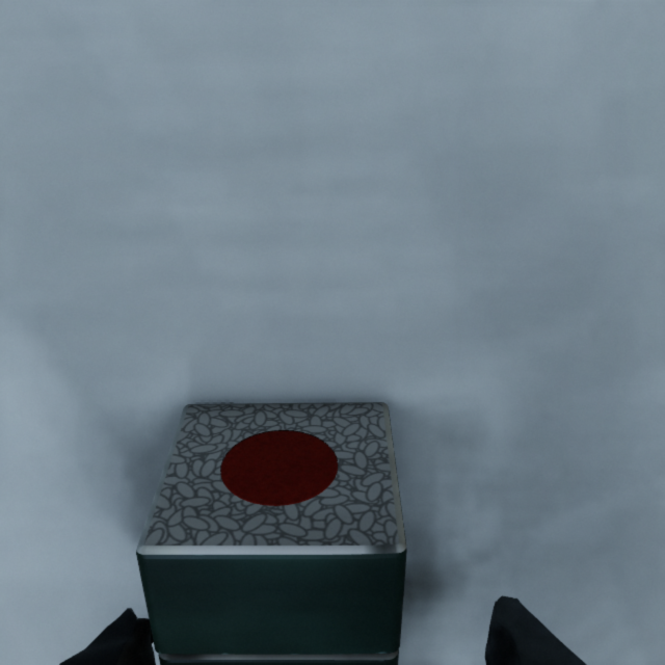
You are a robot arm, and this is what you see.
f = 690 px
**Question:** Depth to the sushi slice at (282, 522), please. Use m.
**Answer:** 0.097 metres

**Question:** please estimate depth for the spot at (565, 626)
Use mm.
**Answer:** 156 millimetres

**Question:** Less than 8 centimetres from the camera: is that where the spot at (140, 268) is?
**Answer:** nope

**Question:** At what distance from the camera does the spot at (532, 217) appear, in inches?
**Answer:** 4.3 inches

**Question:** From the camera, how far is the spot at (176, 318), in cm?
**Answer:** 11.6 centimetres

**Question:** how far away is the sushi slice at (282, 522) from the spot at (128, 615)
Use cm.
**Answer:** 5.1 centimetres

